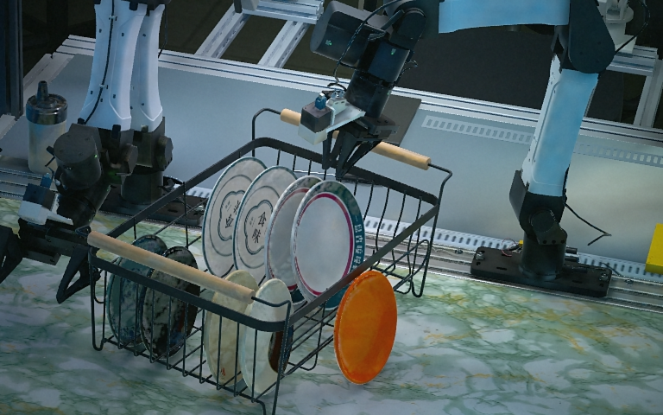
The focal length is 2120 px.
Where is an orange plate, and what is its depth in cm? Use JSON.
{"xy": [362, 341], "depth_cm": 280.8}
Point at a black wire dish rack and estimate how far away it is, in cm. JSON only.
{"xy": [103, 244], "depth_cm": 269.4}
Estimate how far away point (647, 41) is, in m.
4.67
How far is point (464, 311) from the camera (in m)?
2.98
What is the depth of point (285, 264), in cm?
294.7
